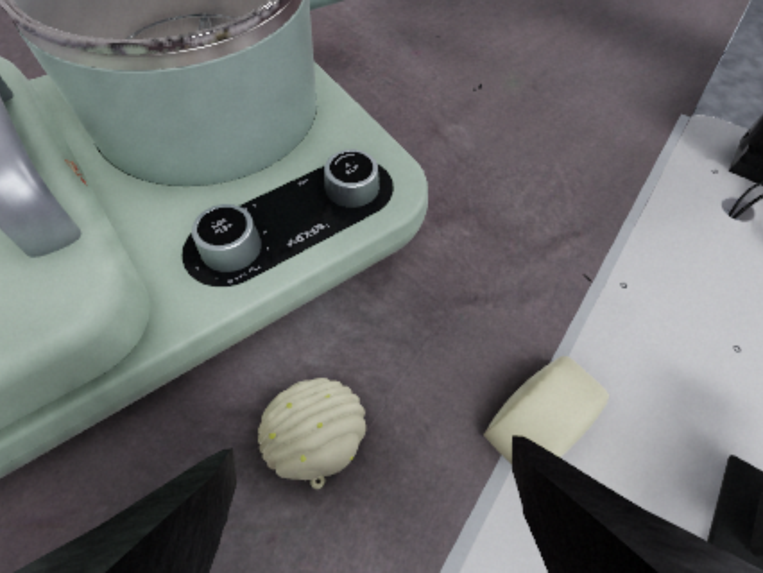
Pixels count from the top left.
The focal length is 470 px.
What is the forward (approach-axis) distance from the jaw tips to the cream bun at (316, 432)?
0.112m.
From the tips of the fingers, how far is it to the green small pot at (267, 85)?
0.219m.
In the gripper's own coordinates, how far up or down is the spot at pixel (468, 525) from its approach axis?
Down: 0.110m.
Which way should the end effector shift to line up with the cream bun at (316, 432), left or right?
Left.
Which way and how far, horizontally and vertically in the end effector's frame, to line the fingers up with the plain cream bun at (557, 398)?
Right: 0.096m / down: 0.043m.
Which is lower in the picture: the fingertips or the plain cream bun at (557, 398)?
The fingertips.
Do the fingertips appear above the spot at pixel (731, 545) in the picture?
Yes.
